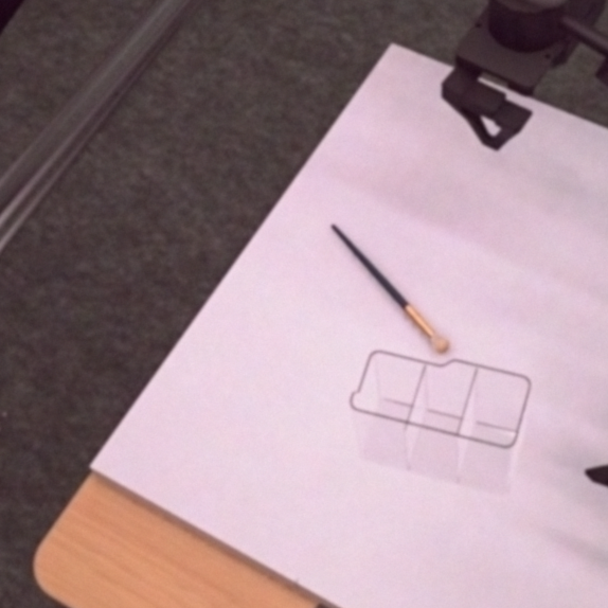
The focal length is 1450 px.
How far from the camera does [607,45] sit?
1013mm

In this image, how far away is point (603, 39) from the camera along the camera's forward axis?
39.90 inches

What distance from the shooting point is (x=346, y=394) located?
1199mm

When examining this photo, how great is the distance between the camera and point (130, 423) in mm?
1206

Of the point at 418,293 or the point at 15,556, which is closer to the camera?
the point at 418,293

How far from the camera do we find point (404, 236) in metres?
1.268

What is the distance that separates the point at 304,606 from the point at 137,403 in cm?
22.1

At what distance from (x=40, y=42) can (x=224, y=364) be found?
117.9 cm

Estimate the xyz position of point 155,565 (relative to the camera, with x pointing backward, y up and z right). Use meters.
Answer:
(-1.165, -0.208, -0.119)

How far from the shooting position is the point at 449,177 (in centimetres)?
129.4

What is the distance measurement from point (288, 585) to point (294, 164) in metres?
1.040

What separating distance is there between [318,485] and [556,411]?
202 millimetres

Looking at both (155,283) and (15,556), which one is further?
(155,283)

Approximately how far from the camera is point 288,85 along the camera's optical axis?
2.168m

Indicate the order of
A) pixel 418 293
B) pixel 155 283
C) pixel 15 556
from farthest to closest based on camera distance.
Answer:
pixel 155 283, pixel 15 556, pixel 418 293

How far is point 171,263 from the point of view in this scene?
2035 mm

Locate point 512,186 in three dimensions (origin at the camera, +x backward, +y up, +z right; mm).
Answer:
(-1282, 104, 184)
